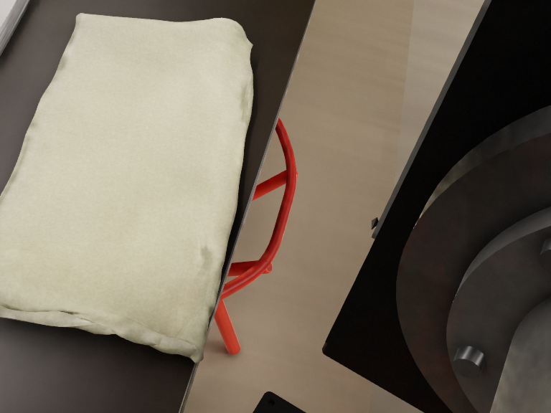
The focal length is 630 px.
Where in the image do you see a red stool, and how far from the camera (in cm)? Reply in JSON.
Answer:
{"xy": [249, 269], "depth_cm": 73.9}

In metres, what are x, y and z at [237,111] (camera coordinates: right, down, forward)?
(-0.035, -0.089, 0.594)

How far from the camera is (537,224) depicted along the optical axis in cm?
15.2

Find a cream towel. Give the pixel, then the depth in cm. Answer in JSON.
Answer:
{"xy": [148, 113], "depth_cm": 56.9}

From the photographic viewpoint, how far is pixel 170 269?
0.460m

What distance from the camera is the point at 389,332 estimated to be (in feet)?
0.903

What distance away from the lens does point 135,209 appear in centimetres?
49.2

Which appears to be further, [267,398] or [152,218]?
[267,398]

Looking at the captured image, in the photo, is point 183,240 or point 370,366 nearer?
point 370,366

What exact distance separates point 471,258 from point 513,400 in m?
0.045

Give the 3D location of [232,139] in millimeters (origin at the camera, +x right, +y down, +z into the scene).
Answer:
(-39, -60, 565)

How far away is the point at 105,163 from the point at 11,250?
120 mm

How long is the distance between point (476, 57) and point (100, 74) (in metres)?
0.469

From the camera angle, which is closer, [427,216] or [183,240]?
[427,216]

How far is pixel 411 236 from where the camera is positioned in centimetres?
18.2

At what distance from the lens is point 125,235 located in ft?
1.549

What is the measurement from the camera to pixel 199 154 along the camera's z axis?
546 mm

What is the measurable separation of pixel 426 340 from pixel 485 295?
42 mm

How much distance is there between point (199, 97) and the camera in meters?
0.598
